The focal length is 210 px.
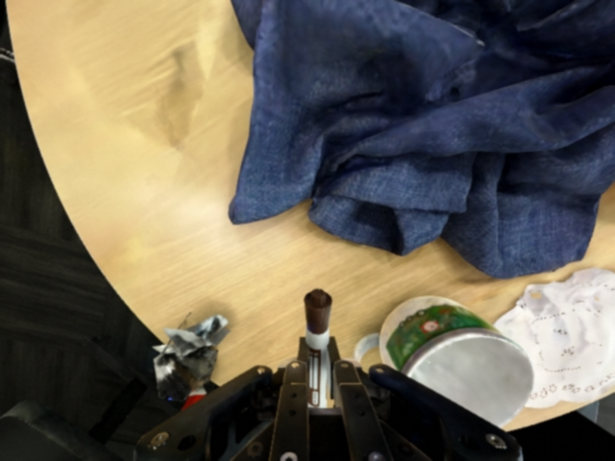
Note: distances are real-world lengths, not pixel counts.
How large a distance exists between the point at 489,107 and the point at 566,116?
63 millimetres

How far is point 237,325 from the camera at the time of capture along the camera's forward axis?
0.267 metres

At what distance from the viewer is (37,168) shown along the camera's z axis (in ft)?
2.920

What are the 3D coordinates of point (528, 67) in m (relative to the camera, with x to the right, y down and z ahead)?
(0.203, -0.150, 0.196)

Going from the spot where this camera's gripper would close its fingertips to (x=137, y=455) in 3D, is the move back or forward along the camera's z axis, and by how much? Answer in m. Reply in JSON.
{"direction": "back", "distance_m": 0.094}

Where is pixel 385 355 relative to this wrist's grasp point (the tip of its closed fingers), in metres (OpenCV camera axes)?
(0.075, 0.040, 0.060)

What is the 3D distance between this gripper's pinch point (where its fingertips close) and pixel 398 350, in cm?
9.3

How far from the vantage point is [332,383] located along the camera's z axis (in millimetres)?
126

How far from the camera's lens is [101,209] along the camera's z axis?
229mm

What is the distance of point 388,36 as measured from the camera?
0.434ft

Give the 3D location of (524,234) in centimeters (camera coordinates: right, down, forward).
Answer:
(25.1, 0.5, 24.7)

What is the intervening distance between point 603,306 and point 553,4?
14.05 inches

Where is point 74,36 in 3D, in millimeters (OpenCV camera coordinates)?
(-210, -176, 192)

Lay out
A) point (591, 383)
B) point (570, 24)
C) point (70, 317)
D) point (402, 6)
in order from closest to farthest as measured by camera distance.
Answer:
point (402, 6), point (570, 24), point (591, 383), point (70, 317)

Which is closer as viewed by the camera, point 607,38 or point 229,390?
point 229,390

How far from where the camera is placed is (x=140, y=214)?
0.759 feet

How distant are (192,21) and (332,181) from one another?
0.192 meters

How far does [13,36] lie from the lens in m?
0.191

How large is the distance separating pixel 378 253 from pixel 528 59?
225mm

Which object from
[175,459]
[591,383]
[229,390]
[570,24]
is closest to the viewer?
[175,459]

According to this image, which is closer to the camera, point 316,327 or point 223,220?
point 316,327

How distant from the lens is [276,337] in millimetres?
274

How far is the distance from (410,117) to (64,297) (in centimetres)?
156.8

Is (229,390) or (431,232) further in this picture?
(431,232)

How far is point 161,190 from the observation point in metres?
0.226

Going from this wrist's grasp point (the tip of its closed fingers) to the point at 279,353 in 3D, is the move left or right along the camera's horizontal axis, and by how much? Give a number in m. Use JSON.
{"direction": "left", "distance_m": 0.044}

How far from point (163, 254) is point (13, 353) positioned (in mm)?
1690
